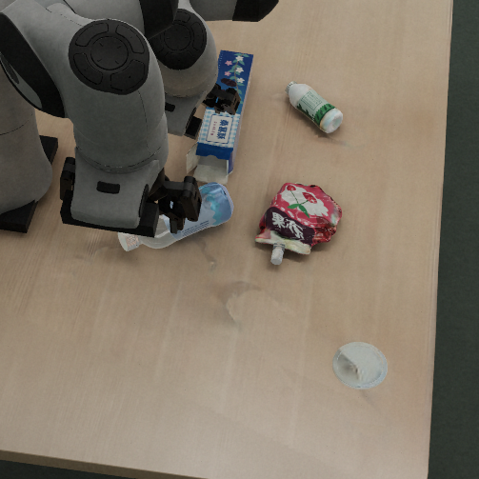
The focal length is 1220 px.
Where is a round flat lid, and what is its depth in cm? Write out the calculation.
Pixel: (352, 372)
Edges: (332, 365), (387, 365)
Apparent size = 387 − 332 = 55 px
Physical size ≈ 7.4 cm
Depth = focal length × physical size ÷ apparent size = 1220 × 7.4 ÷ 55 = 164.1 cm
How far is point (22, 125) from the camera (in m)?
1.631
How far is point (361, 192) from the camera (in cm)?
184.3
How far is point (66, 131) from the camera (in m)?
1.843
